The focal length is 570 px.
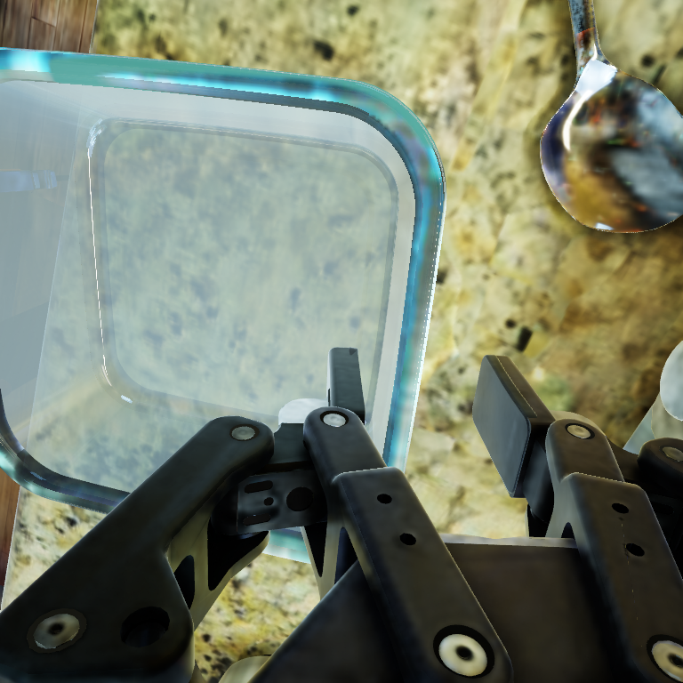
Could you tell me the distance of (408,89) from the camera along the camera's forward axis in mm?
200

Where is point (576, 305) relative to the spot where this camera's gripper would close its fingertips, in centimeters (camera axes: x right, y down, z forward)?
(6.7, -2.5, 4.9)

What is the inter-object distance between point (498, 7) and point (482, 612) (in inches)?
7.30

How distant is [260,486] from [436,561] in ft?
0.141

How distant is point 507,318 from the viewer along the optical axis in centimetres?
22.1

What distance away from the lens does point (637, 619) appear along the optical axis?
71 millimetres

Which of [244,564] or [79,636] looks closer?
[79,636]

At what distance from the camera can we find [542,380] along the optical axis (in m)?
0.226

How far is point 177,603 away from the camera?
73 mm

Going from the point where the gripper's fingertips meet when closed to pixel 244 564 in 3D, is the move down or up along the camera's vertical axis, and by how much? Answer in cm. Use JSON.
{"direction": "down", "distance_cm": 3.2}

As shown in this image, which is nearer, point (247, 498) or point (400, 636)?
point (400, 636)

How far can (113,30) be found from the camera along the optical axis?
0.707 ft

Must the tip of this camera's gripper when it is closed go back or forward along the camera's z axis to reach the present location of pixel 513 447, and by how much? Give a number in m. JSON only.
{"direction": "back", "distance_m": 0.029}

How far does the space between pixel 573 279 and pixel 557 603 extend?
15.3 centimetres

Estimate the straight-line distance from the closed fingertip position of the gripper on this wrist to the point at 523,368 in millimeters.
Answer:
81

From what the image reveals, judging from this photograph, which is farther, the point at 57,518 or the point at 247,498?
the point at 57,518

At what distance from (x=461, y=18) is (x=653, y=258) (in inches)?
4.16

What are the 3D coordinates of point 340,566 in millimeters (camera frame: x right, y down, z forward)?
(0, 38, 95)

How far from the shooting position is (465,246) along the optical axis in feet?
0.704

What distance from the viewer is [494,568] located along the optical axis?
8.5cm

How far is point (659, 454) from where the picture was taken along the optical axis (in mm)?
114

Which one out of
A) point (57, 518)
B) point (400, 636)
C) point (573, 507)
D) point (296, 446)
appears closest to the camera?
point (400, 636)

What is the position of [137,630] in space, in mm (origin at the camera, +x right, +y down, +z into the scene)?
(-26, 36, 72)

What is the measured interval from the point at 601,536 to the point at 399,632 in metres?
0.036

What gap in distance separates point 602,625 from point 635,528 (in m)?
0.018

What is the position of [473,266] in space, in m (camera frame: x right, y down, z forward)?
(0.050, -0.029, 0.217)

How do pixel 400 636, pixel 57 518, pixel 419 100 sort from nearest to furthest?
pixel 400 636
pixel 419 100
pixel 57 518
